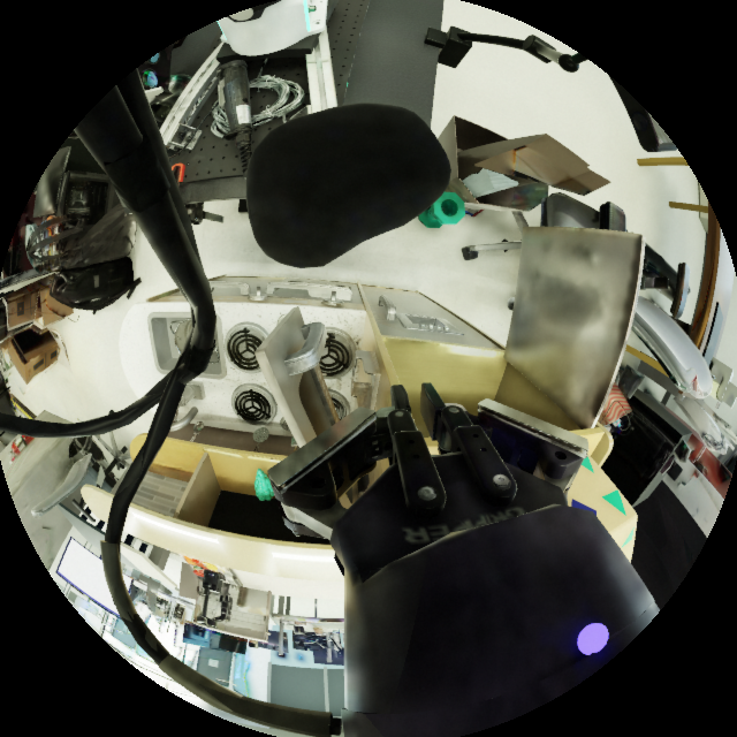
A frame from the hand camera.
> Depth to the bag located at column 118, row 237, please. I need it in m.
roughly 0.694 m
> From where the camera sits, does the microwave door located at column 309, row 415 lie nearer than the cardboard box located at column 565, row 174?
yes
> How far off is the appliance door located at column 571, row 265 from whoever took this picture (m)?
roughly 0.259 m
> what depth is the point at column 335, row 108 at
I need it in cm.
roughly 1.5 cm
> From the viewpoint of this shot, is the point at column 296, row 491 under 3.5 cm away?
no
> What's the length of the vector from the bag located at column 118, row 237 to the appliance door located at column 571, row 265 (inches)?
roughly 61.5 in
